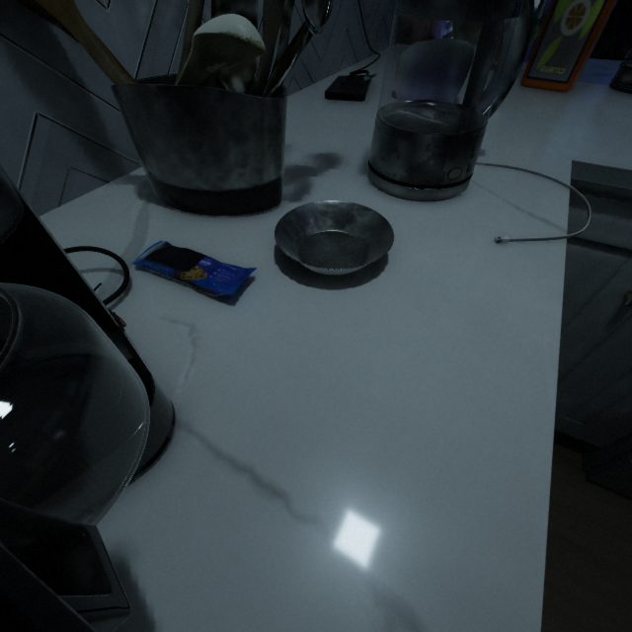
1. Which one is closer up, the orange container at 552,64 or the electric kettle at 452,67?
A) the electric kettle
B) the orange container
A) the electric kettle
2. distance the blue packet at 164,253 and the electric kettle at 452,67
A) 0.80 meters
B) 0.38 meters
B) 0.38 meters
3. Please report the distance between the lens and the surface at 190,317.
A) 0.31 meters
B) 0.49 meters
A) 0.31 meters
4. How far away from the viewer does the white kitchen utensil at 230,34 sit?
A) 0.08 meters
B) 0.30 meters
C) 0.19 meters
D) 0.12 meters
B) 0.30 meters
